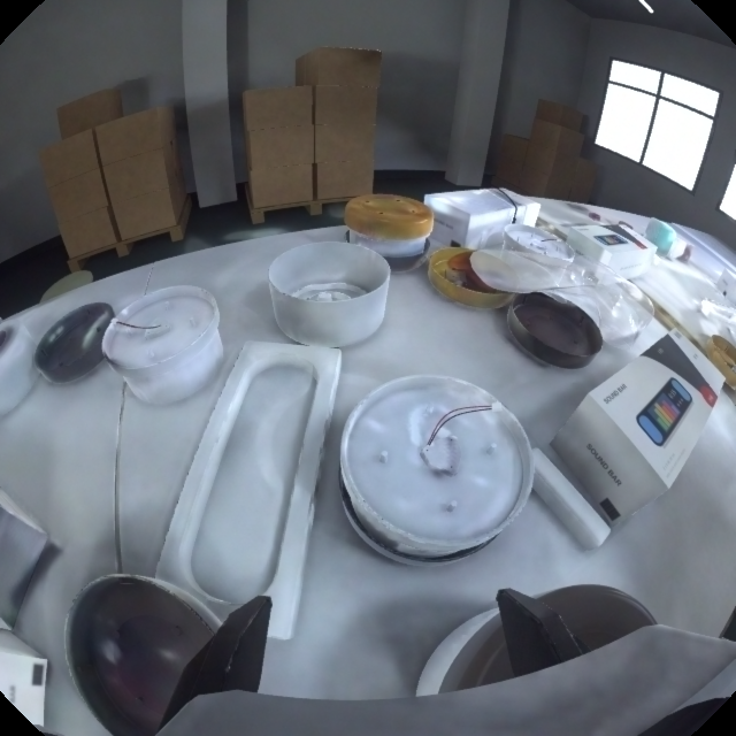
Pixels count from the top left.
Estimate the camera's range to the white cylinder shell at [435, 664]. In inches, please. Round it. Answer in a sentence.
From the lens, the white cylinder shell at [435, 664] is about 7in away.

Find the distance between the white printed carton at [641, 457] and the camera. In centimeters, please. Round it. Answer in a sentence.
Measured from the camera, the white printed carton at [641, 457] is 25cm away.

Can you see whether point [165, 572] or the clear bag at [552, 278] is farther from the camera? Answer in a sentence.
Seen from the camera, of point [165, 572] and the clear bag at [552, 278] the further one is the clear bag at [552, 278].

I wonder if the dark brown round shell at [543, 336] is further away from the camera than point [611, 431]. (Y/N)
Y

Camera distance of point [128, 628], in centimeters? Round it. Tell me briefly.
Point [128, 628] has a depth from the camera of 18cm.

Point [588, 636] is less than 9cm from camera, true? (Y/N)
N

